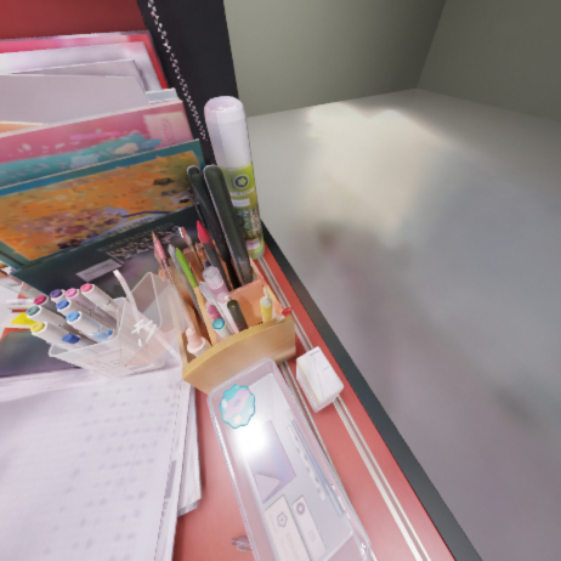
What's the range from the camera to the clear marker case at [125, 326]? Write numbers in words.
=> twenty-five centimetres
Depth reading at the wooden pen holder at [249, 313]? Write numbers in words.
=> thirty-two centimetres
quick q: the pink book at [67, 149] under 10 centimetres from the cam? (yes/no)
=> no
